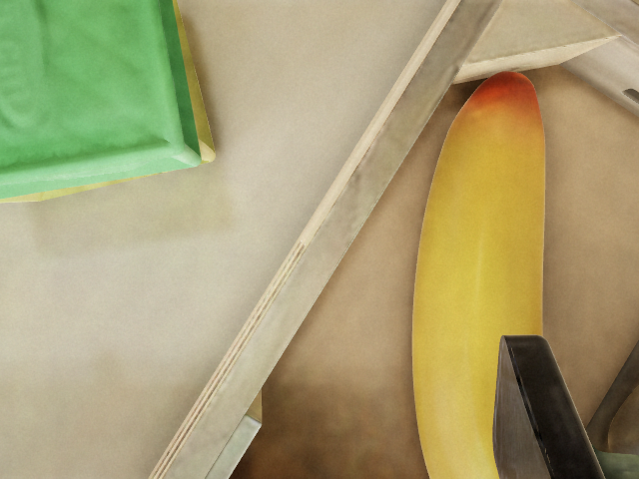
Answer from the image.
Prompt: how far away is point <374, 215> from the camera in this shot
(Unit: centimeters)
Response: 27.3 centimeters.

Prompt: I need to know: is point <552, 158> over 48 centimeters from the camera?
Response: No.

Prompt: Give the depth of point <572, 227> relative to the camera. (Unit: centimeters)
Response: 27.7 centimeters.

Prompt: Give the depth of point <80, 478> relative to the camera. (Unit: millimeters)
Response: 277 millimeters.

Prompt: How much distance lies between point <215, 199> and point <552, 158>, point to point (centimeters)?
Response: 10.2 centimeters.

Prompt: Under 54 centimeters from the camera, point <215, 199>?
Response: Yes.

